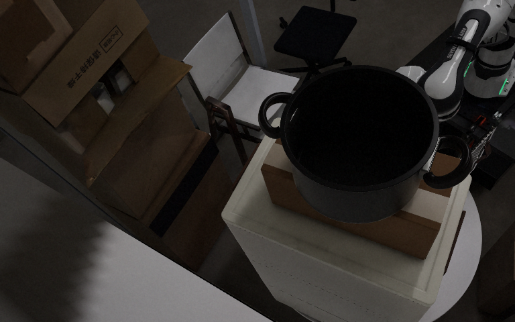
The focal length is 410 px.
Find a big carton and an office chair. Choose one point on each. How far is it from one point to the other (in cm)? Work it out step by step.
Big carton: at (192, 225), depth ≈ 226.9 cm
Office chair: at (332, 31), depth ≈ 270.7 cm
Offset in the image plane ≈ 146.7 cm
Depth offset = 270.7 − 226.9 = 43.8 cm
Distance = √(offset in the image plane² + depth offset²) = √(146.7² + 43.8²) = 153.1 cm
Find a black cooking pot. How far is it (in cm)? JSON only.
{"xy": [381, 151], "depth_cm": 76.5}
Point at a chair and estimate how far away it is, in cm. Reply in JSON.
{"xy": [210, 62], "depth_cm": 225.9}
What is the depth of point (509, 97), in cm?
159.6
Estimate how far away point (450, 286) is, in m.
1.53
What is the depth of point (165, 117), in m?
1.82
